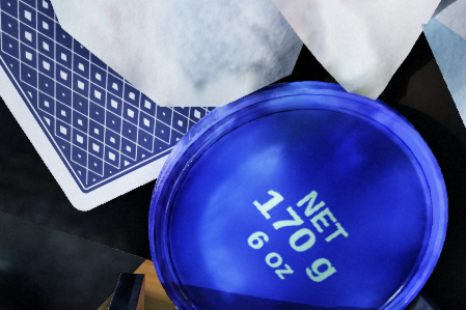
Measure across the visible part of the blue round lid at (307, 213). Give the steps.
Physical span ≈ 8.6 cm
Endpoints: (158, 279), (435, 158)
Span in the image = √((435 - 158)² + (279 - 158)²) = 302 px
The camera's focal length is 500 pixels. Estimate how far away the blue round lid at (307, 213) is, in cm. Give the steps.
Distance = focal length · physical span / span in the image = 500 · 8.6 / 302 = 14.2 cm
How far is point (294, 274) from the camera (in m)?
0.152
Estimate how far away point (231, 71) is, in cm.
12.4
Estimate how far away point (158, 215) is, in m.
0.143
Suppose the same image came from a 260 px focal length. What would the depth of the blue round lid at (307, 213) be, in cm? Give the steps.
Distance = focal length · physical span / span in the image = 260 · 8.6 / 302 = 7.4 cm
